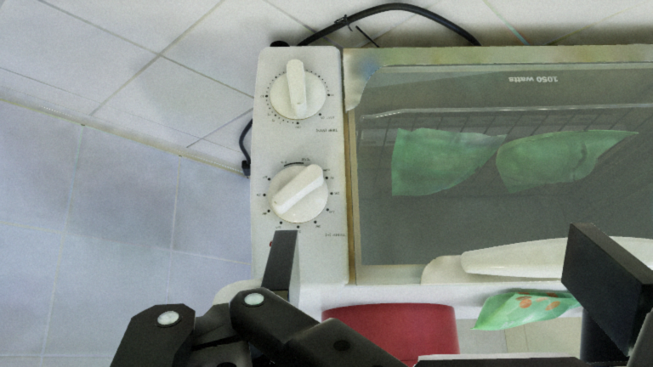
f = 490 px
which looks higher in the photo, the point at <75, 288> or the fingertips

The fingertips are higher in the photo.

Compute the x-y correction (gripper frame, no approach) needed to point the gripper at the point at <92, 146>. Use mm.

Aligning the claw with the point at <92, 146> in the end effector's frame takes 274 mm left and 61 mm down.

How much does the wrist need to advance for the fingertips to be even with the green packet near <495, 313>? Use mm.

138 mm from the fingertips.

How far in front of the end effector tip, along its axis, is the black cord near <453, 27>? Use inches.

Around 9.5 in to go.

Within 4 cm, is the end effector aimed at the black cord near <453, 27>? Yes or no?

no

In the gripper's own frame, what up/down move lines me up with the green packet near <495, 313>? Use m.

You'd move 0.128 m down.

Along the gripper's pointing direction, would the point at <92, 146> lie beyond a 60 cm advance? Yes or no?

no

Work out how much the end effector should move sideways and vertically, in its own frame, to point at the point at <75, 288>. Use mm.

It's 267 mm left and 172 mm down in the gripper's frame.

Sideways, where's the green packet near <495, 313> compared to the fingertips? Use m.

My estimate is 0.085 m right.

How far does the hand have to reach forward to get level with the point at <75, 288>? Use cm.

That'd be 24.2 cm.

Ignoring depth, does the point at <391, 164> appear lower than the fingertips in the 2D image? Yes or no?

No.

